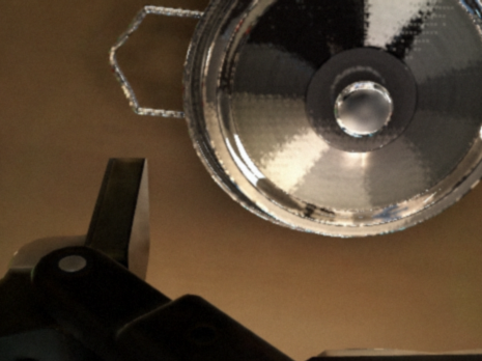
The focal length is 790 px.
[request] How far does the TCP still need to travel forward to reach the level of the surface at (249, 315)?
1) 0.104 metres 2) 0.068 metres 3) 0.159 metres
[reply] 1)
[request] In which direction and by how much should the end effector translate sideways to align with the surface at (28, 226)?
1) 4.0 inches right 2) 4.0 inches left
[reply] 2)
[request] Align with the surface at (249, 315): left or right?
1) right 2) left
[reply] 2)
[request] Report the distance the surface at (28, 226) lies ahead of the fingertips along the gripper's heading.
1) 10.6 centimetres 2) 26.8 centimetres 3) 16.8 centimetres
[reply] 1)
